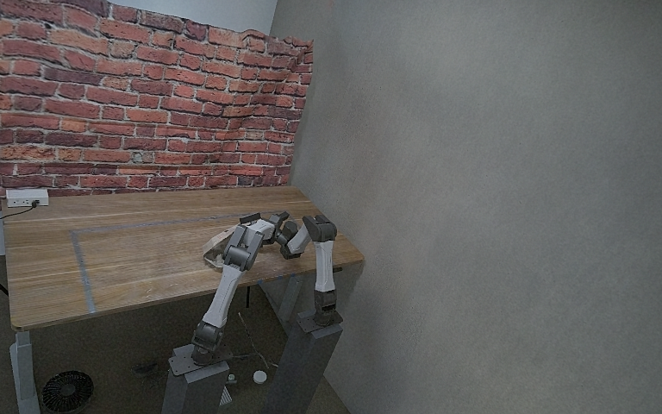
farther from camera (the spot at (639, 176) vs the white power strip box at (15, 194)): white power strip box at (15, 194)
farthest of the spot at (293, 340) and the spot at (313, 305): spot at (313, 305)
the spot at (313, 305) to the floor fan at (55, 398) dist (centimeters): 136
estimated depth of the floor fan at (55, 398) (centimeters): 188
